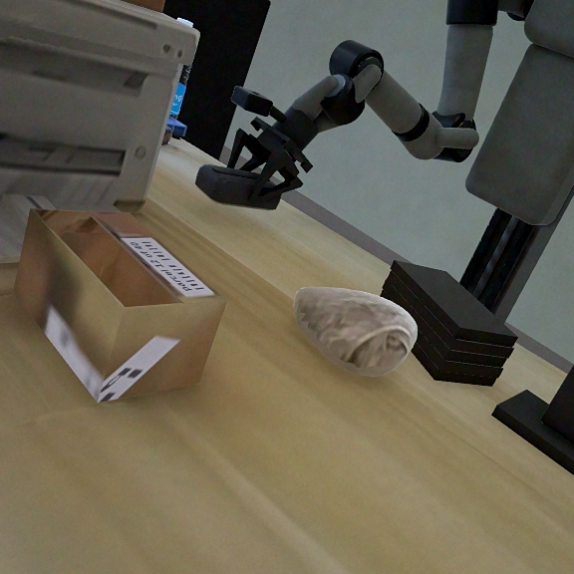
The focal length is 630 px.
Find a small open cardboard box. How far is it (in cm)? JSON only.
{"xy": [67, 270], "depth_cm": 48.6}
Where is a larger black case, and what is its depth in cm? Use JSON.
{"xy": [221, 177], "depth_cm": 86.7}
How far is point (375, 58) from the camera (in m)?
0.898
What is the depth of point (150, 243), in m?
0.547
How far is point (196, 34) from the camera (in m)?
0.734
